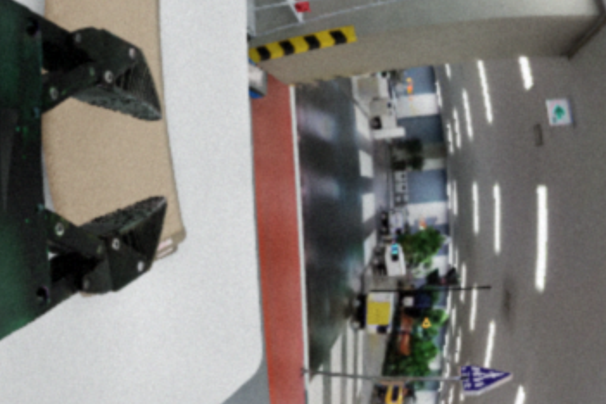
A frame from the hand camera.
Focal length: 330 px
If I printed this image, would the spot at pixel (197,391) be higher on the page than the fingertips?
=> no
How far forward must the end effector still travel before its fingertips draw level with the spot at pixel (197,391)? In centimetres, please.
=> 16.6
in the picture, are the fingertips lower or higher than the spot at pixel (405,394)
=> higher
